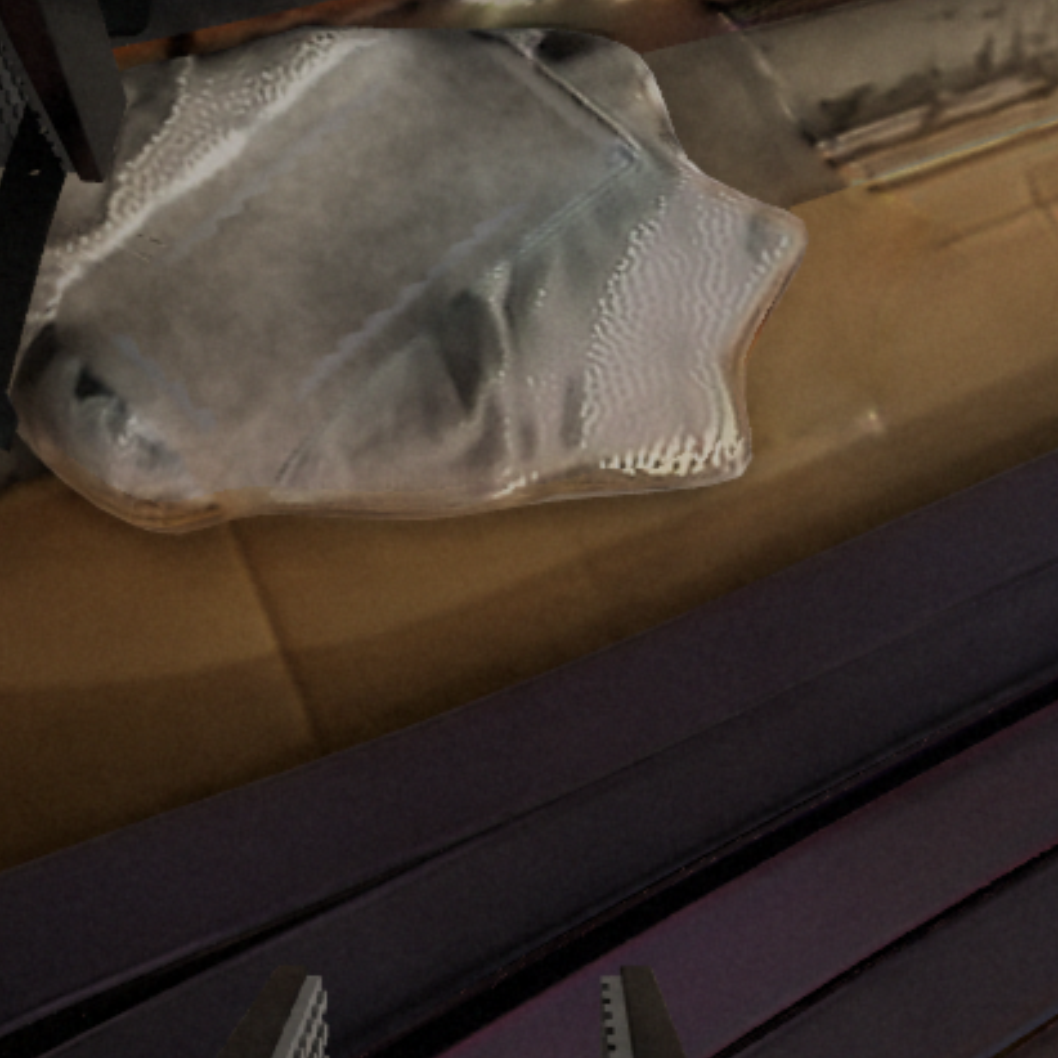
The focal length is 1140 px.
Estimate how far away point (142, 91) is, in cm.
34.8
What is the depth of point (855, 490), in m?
0.395
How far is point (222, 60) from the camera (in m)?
0.356
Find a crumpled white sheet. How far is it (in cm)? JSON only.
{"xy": [405, 243], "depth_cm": 35.5}
